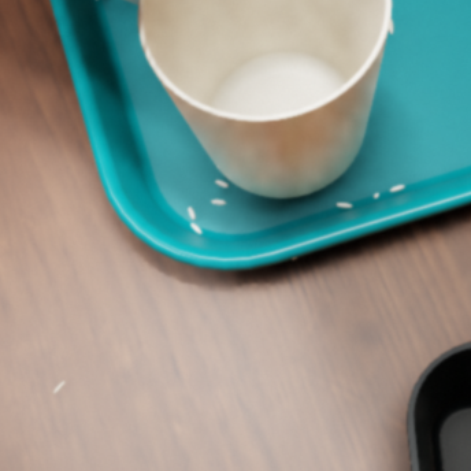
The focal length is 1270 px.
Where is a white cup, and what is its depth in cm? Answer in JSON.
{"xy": [299, 55], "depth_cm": 45.9}
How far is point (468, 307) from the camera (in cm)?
43.2
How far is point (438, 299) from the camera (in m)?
0.434
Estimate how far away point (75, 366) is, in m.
0.440
